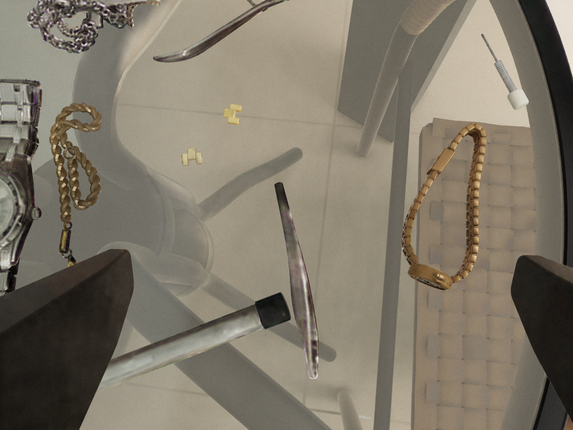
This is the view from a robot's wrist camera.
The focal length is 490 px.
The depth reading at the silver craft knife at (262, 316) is 9.2 in.
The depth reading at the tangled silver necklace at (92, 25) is 10.8 in.
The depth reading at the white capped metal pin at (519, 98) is 9.9 in.
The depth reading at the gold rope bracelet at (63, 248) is 10.0 in.
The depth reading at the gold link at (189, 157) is 10.3 in.
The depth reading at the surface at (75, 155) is 10.3 in.
